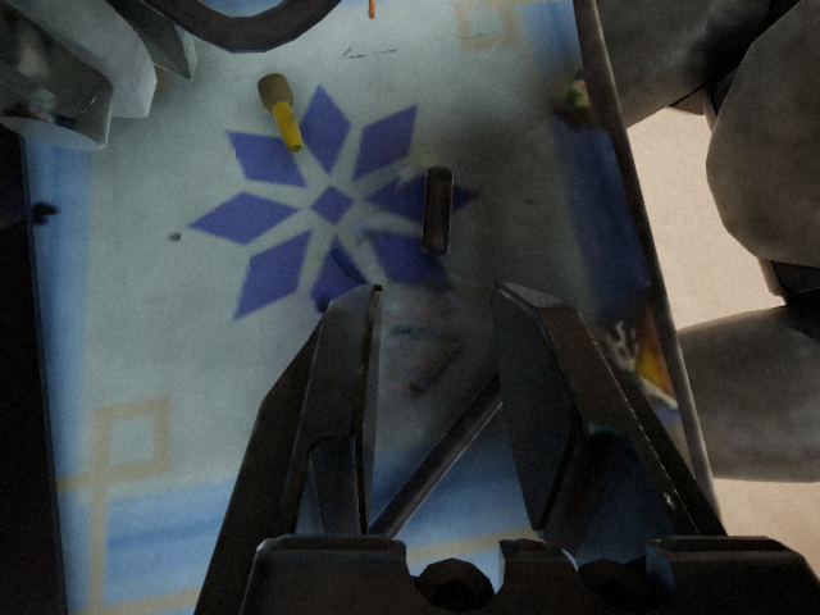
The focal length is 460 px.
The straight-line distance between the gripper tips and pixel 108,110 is 99 mm.
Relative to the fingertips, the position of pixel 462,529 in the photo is lower.
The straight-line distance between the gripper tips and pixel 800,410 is 229 mm.
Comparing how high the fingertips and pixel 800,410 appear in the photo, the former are higher.
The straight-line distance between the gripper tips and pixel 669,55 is 251 mm.
